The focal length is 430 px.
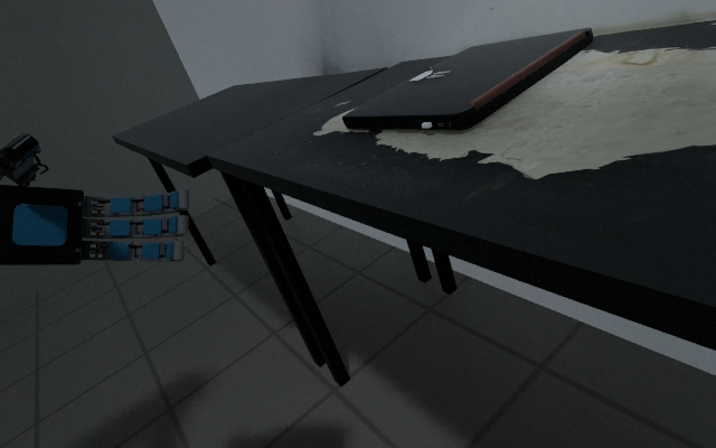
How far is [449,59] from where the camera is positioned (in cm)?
89.8

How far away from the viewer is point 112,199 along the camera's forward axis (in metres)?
0.608

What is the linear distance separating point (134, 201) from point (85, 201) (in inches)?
2.38

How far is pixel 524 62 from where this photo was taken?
0.695m

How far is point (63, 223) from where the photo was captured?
57.3 cm

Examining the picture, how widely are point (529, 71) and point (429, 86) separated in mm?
166

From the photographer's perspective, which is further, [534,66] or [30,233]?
[534,66]

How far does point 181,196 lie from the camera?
57.6 cm

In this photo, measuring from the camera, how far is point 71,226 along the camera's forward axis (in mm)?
580

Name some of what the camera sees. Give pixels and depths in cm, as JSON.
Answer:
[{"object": "black closed laptop", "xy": [477, 85], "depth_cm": 66.1}]

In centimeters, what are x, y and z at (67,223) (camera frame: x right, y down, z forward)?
(-38.6, -0.1, 57.8)

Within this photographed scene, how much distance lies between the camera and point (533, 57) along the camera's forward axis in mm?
702

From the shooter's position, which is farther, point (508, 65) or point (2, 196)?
point (508, 65)

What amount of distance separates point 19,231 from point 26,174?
75 millimetres

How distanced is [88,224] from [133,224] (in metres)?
0.055

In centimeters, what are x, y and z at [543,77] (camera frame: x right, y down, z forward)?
(28.8, -22.7, 67.7)

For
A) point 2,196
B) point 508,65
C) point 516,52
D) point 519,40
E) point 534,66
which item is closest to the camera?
point 2,196

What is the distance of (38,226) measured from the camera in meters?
0.559
